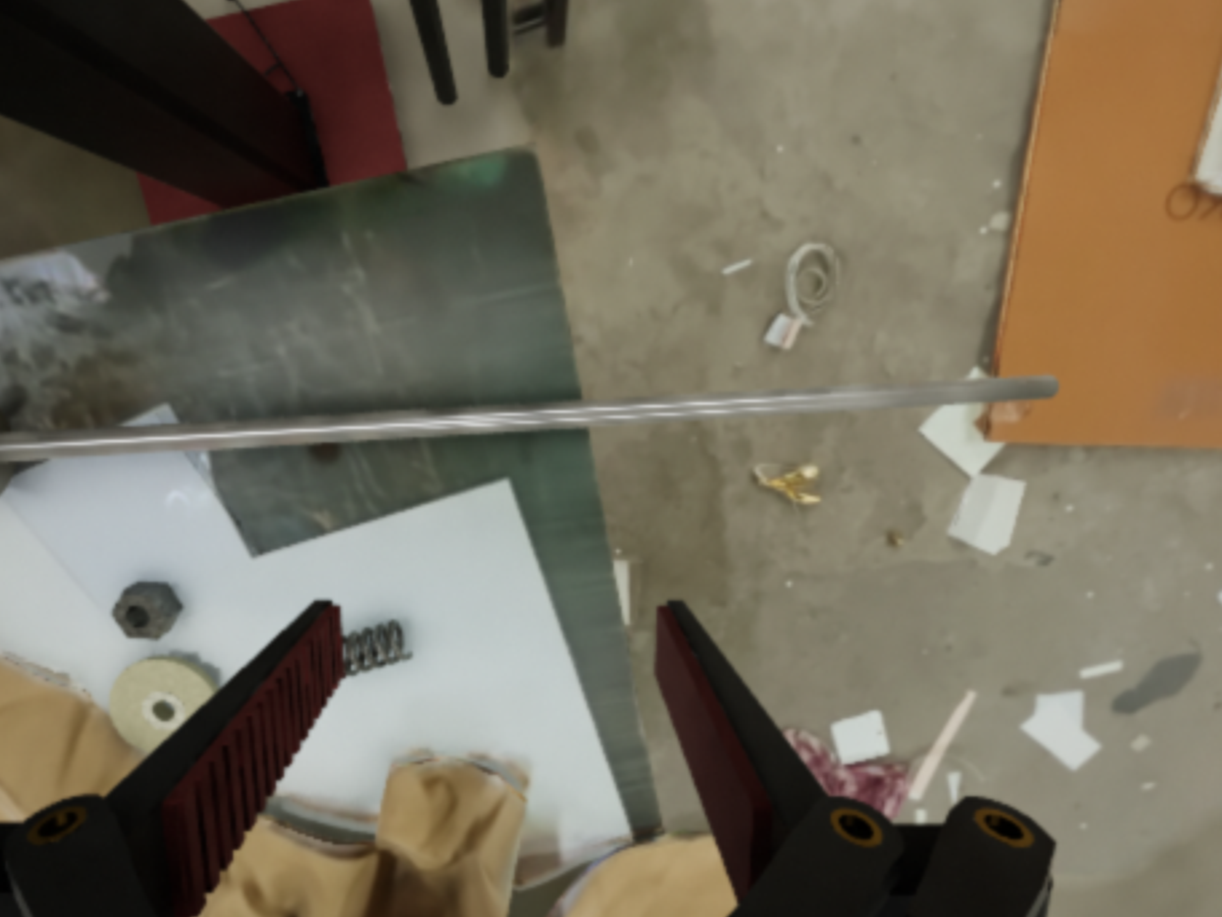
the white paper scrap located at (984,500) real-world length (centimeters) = 13.9
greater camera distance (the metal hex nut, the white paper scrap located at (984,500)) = white paper scrap
